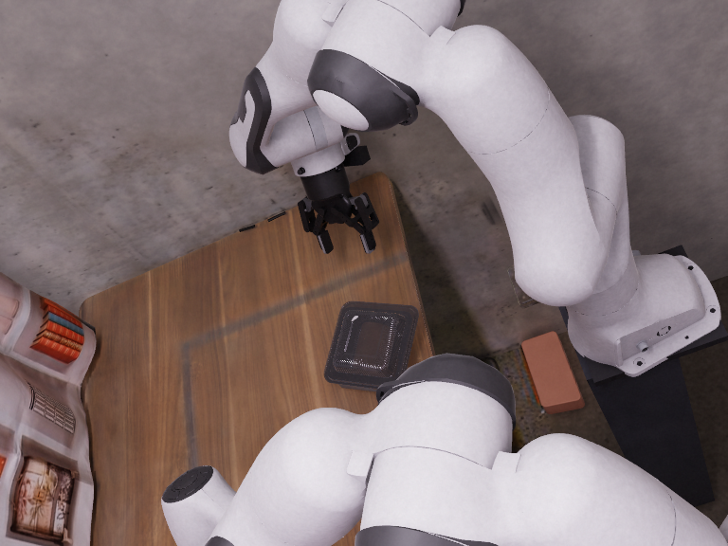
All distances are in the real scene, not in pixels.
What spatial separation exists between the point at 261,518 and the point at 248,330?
872 mm

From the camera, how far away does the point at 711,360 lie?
2078mm

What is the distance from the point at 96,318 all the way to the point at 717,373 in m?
1.486

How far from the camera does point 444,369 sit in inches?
27.08

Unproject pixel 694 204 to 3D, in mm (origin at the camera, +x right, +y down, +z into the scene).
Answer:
(757, -158, 1898)

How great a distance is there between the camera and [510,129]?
0.847m

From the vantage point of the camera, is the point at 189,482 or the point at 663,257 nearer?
the point at 189,482

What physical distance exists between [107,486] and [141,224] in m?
0.515

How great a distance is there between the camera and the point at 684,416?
1466 mm

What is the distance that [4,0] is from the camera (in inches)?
48.75

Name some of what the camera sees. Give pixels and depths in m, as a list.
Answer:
- reddish-orange box (555, 393): 2.137 m
- gray clamshell container (379, 354): 1.352 m

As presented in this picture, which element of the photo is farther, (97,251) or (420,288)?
(420,288)

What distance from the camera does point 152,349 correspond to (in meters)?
1.671

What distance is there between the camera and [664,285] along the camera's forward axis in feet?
3.899

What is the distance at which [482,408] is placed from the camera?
0.667 m

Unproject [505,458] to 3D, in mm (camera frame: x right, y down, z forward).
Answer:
(110, 144, 645)

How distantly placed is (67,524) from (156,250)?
1.894ft

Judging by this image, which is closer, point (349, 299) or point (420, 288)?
point (349, 299)
